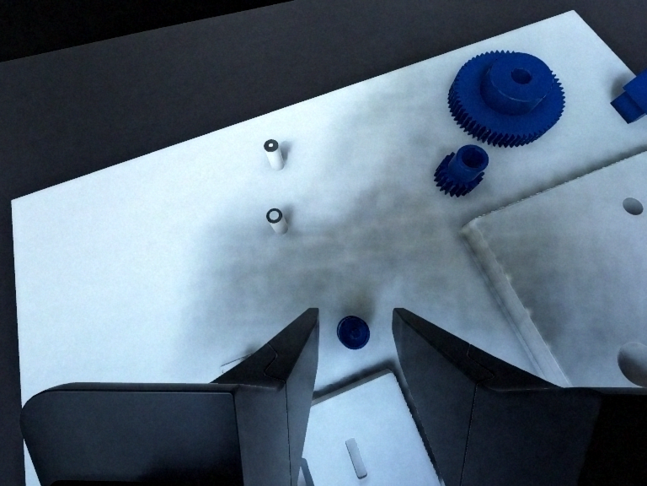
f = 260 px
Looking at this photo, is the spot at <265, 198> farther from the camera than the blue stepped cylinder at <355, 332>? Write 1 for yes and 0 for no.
1
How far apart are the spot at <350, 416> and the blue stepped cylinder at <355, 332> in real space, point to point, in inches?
1.4 in
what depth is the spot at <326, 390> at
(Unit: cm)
12.1 cm
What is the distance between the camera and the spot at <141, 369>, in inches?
4.9 in
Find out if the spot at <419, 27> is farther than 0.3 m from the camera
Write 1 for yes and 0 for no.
0
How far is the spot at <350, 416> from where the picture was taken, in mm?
110 mm
